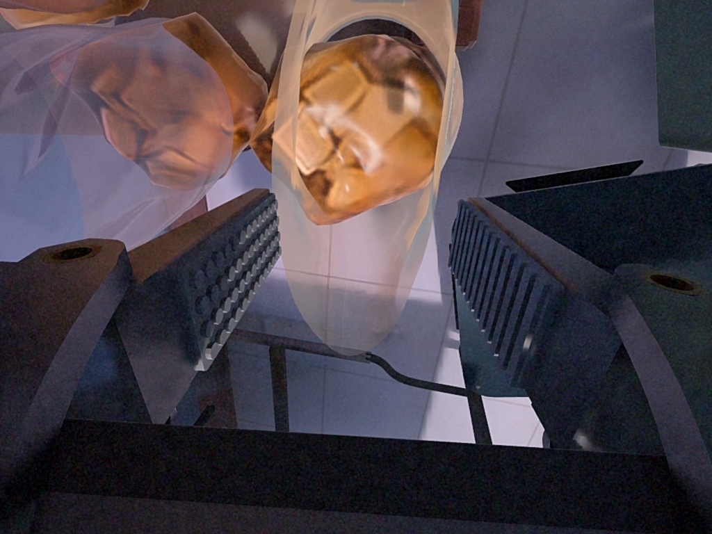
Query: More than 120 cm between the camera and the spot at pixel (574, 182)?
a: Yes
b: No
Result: b: No
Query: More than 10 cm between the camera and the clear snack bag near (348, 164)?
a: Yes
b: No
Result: a: Yes
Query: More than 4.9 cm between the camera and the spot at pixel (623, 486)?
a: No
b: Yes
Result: a: No
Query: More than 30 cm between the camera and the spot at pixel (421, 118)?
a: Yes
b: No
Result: b: No
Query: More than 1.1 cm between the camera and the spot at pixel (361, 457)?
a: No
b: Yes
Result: b: Yes
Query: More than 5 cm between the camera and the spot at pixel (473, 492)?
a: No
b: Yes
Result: a: No
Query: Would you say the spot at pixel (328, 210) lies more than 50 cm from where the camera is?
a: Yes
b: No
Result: b: No
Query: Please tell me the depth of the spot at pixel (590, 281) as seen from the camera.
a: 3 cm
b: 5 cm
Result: b: 5 cm
